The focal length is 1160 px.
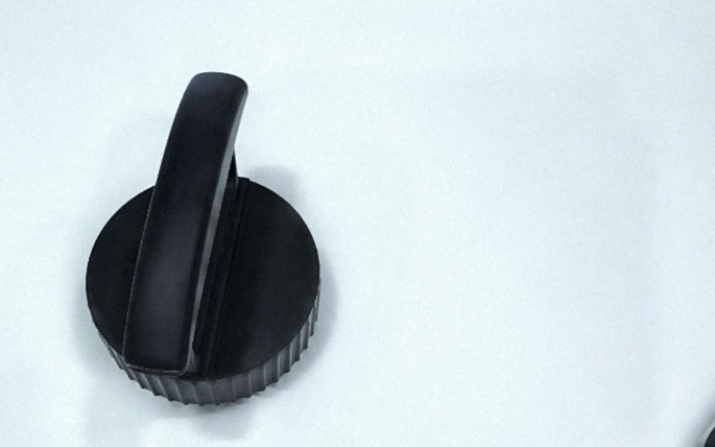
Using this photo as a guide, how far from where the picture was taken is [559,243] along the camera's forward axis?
1.214 feet

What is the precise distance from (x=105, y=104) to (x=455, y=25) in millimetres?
125

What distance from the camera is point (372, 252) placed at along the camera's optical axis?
36.8 centimetres

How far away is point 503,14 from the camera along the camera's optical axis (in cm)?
41.8

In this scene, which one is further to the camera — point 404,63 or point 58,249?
point 404,63

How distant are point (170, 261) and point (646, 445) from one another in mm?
148

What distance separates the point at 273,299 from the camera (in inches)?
13.16

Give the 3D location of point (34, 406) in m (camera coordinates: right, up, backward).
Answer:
(-0.096, -0.054, -0.339)

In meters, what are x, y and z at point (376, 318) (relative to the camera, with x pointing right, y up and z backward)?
(0.006, -0.029, -0.356)

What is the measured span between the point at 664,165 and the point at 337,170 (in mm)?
106

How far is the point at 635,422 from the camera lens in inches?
13.38

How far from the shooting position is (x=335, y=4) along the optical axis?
1.376ft

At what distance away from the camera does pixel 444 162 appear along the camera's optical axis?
1.264ft

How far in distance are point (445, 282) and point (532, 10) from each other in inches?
4.47

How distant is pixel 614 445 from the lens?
336 millimetres

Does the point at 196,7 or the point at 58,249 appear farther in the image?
the point at 196,7
